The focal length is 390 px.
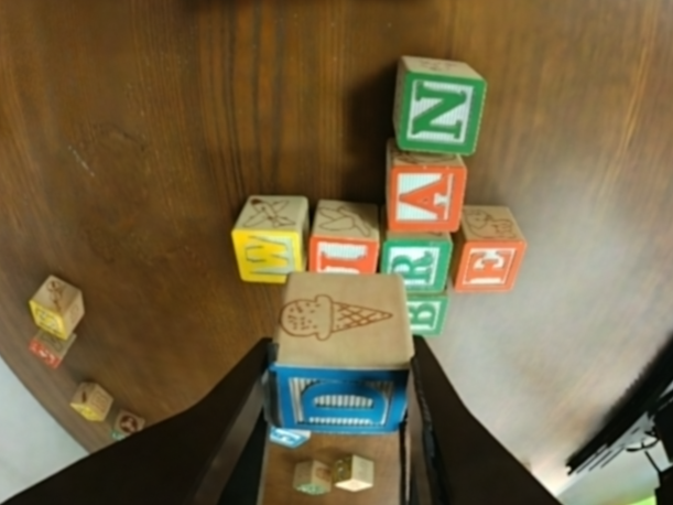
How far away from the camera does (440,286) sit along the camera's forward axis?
17.9 centimetres

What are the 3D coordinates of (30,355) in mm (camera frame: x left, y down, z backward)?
(344, 132, -345)

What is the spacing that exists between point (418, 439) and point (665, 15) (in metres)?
0.20

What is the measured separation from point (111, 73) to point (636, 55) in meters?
0.25

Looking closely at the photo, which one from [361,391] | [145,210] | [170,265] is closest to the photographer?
[361,391]

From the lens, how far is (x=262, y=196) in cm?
18.9

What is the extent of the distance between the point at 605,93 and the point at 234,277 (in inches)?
8.72

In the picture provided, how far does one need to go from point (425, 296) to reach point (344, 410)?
107mm

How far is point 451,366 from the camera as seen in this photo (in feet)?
0.88

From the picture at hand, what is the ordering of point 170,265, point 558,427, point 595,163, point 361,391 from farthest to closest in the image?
point 558,427 → point 170,265 → point 595,163 → point 361,391

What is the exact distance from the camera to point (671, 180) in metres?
0.17

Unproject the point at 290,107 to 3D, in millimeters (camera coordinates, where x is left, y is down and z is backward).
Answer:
(20, -62, -161)

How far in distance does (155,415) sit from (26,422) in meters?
0.27

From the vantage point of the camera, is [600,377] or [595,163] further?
[600,377]

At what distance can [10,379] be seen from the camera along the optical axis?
1.275 ft

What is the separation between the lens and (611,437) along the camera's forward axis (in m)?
0.33

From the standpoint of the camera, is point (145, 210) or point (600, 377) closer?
point (145, 210)

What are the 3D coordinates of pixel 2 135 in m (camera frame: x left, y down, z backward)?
(0.211, -0.064, -0.176)

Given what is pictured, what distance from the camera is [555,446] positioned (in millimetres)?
373

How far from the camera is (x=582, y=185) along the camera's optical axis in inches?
6.84

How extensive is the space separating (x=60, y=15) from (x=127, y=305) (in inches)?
7.74

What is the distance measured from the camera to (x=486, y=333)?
245mm

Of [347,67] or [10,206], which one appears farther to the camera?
[10,206]
